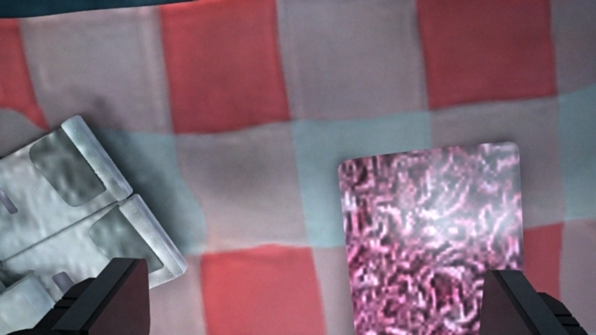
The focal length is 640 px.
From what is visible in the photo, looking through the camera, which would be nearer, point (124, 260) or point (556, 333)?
point (556, 333)

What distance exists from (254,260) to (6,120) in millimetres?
92

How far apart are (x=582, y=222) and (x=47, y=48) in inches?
6.99

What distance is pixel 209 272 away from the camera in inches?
8.40

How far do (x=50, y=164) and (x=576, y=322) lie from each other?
0.152m

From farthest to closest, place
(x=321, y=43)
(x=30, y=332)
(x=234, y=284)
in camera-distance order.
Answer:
(x=234, y=284)
(x=321, y=43)
(x=30, y=332)

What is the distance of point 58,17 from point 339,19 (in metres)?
0.086

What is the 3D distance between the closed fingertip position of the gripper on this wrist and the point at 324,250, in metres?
0.055

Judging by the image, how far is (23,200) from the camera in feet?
0.666

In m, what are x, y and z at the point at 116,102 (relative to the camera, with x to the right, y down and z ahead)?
(-0.057, -0.021, 0.202)

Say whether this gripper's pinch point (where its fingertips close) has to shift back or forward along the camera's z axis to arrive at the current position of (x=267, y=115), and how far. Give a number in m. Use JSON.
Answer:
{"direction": "forward", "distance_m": 0.044}

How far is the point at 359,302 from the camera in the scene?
207 mm

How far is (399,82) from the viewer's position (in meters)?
0.195

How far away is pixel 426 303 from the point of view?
0.210 metres

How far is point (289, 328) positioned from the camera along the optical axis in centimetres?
21.5

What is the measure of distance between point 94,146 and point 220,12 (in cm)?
5.4

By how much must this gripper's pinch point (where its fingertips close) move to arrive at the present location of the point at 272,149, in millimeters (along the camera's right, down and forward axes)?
(-12, -36, 47)

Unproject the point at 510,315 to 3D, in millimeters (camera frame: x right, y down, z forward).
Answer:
(42, 29, 125)

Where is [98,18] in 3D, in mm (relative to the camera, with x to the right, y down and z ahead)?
(-61, -46, 195)

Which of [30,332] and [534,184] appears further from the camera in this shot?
[534,184]

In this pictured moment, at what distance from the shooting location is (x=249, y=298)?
21.4 centimetres

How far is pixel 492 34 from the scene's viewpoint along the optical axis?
19.1 centimetres

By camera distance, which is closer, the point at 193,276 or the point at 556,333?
the point at 556,333

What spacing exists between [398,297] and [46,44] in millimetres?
138

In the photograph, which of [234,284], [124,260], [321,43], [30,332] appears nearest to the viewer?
[30,332]

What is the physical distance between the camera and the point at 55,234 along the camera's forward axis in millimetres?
205

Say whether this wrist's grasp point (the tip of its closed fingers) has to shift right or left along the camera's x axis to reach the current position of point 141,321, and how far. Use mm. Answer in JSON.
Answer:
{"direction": "left", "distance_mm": 39}
